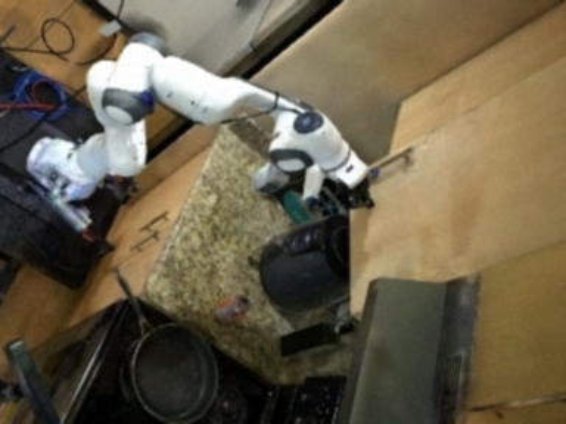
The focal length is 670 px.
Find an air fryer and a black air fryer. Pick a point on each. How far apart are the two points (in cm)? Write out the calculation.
Air fryer: at (274, 245), depth ≈ 219.8 cm
Black air fryer: at (314, 248), depth ≈ 211.8 cm
Difference in the image plane ≈ 12.4 cm
Depth difference = 219.8 - 211.8 = 8.0 cm
Distance = √(difference in the image plane² + depth difference²) = √(12.4² + 8.0²) = 14.8 cm
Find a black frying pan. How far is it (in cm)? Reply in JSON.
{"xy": [176, 359], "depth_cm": 192.9}
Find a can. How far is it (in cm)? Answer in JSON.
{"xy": [238, 306], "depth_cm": 206.2}
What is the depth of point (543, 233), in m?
1.304
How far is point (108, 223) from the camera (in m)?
2.162
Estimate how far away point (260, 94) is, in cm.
157.1
